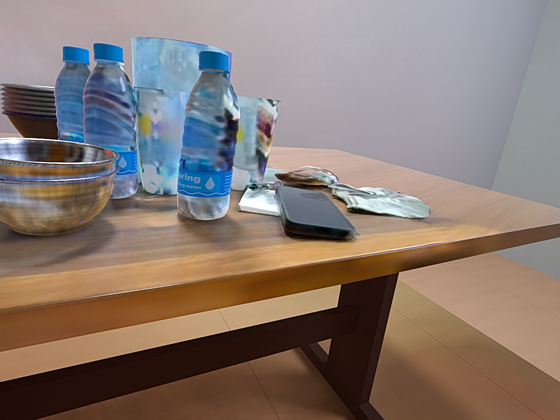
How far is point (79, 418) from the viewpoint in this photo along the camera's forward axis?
925 millimetres

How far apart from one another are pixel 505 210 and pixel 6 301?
27.11 inches

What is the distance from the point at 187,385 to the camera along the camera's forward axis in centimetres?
107.2

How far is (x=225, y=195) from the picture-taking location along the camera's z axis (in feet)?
1.24

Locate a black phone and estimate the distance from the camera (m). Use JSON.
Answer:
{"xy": [313, 207], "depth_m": 0.427}

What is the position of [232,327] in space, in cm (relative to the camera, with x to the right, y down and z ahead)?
(-19.2, 47.6, 136.6)

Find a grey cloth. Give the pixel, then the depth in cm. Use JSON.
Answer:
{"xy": [355, 201], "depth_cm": 51.0}

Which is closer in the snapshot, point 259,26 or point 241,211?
point 241,211

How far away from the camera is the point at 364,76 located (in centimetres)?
170.3

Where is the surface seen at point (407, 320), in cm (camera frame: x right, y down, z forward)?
(58.5, 50.6, 155.6)

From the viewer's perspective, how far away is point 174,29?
1.25 m

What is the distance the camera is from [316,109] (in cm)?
163.4

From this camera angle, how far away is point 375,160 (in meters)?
1.07

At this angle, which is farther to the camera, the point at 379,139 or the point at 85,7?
the point at 379,139

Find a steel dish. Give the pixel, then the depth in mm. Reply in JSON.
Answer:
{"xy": [46, 90], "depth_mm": 620}

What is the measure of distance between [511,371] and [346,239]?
137.1cm

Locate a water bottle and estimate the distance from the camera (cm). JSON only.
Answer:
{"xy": [206, 170], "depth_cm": 35.9}

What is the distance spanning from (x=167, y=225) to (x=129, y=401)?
901 millimetres

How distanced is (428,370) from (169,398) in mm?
911

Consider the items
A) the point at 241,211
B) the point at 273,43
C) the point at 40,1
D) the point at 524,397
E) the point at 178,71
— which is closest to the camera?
the point at 241,211

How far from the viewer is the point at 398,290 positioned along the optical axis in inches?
71.40
